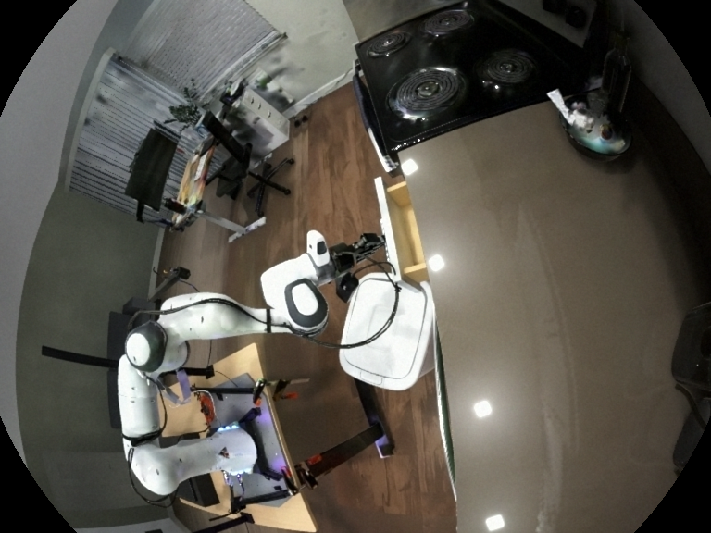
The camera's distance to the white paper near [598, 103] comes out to 31.0 centimetres.
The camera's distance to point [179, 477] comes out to 38.6 centimetres.
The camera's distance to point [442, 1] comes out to 71.8 centimetres.
